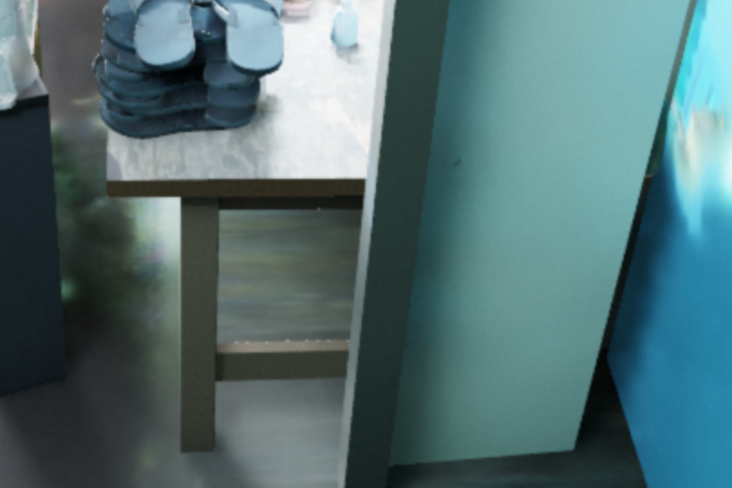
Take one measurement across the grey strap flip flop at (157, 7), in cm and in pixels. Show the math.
Physical size ≈ 9.3 cm
Opposite edges: (130, 7), (192, 7)
Size in pixels = 192 − 130 = 62 px
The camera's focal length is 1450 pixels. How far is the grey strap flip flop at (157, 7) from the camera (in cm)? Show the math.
Distance from the camera = focal length × physical size / size in pixels = 1450 × 9.3 / 62 = 217.5 cm
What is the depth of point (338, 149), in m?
2.27
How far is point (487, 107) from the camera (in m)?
2.15
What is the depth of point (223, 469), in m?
2.58
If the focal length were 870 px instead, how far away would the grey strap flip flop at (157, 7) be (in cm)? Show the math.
Distance from the camera = focal length × physical size / size in pixels = 870 × 9.3 / 62 = 130.5 cm
